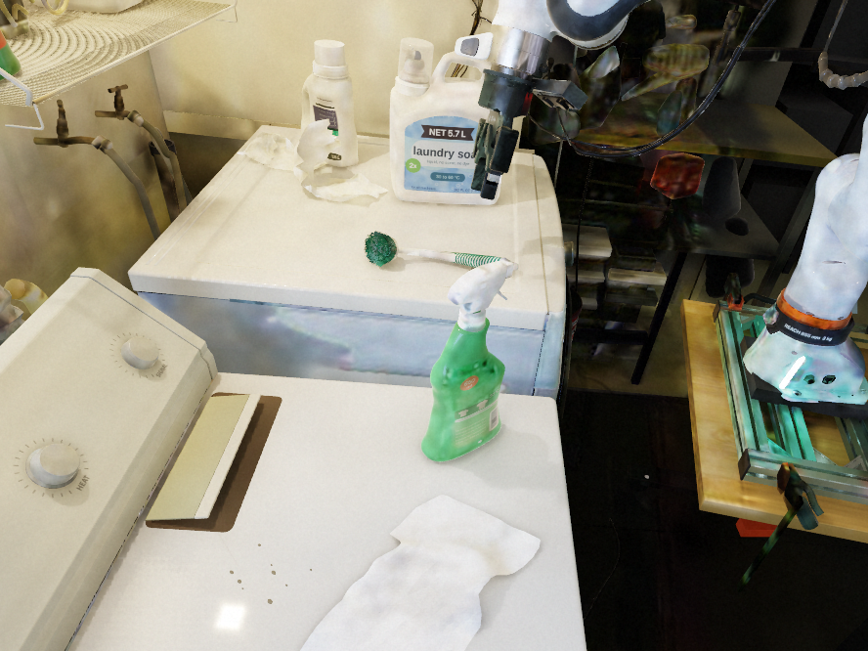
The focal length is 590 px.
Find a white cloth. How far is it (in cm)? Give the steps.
Position in the image: (416, 603)
Edge pixels: (371, 565), (473, 635)
Apparent size = sqrt((473 - 371)**2 + (635 - 565)**2) = 124 px
Actual size ~ 13.1 cm
Depth = focal length * actual size / apparent size = 590 * 13.1 / 124 = 62.3 cm
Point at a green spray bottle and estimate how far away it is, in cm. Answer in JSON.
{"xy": [475, 372], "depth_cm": 70.4}
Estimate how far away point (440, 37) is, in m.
1.367
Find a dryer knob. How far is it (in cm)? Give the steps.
Position in the image: (44, 472)
Edge pixels: (52, 443), (52, 488)
Apparent size = 488 - 443 = 45 px
Actual size ~ 4.4 cm
Depth = focal length * actual size / apparent size = 590 * 4.4 / 45 = 57.7 cm
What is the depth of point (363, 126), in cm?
150.3
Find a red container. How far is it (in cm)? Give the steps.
Position in the image: (677, 178)
Edge pixels: (670, 198), (683, 152)
Apparent size = sqrt((683 - 670)**2 + (198 - 152)**2) = 48 px
Actual size ~ 14.2 cm
Depth = focal length * actual size / apparent size = 590 * 14.2 / 48 = 174.5 cm
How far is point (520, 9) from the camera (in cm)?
77.7
